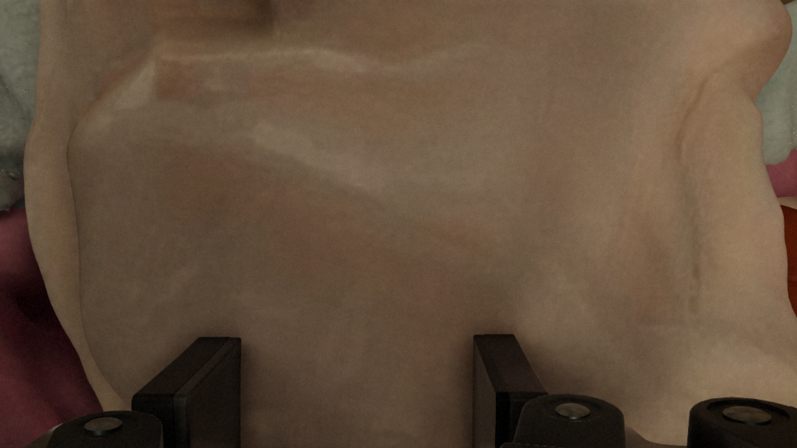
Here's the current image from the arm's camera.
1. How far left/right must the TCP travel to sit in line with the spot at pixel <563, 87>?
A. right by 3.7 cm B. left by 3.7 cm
A.
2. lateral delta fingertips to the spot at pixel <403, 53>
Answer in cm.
right by 0.7 cm
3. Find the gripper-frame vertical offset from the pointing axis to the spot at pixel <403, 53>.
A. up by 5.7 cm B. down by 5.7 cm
A.
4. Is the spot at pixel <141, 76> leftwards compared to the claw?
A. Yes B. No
A.
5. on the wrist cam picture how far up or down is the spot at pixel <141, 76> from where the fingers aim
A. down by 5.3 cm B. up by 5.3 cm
B.
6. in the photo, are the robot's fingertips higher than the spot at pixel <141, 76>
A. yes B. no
B.
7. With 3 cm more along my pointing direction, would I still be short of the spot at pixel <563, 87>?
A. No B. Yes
A.
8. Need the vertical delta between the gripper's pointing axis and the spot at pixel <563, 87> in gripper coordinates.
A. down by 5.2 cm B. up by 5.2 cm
B.
